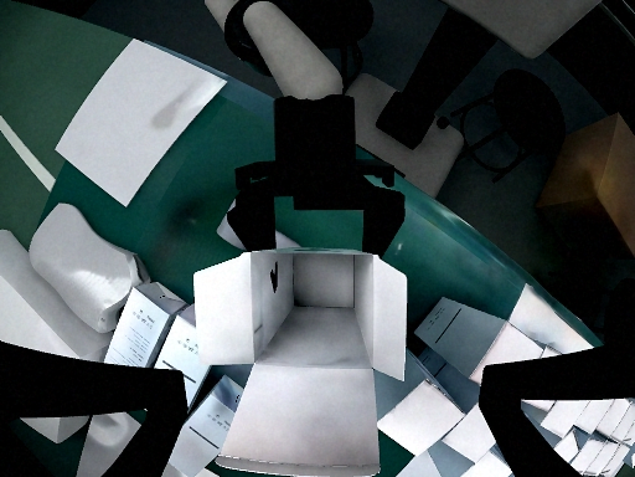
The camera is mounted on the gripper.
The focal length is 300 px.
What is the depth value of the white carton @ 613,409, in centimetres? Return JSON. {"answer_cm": 24.2}
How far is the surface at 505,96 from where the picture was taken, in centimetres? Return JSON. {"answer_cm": 72.2}
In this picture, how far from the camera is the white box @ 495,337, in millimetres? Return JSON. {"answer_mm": 251}
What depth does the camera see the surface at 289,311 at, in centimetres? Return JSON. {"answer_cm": 31.1}
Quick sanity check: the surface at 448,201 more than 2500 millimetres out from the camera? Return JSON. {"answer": false}
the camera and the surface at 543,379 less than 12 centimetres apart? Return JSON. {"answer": true}
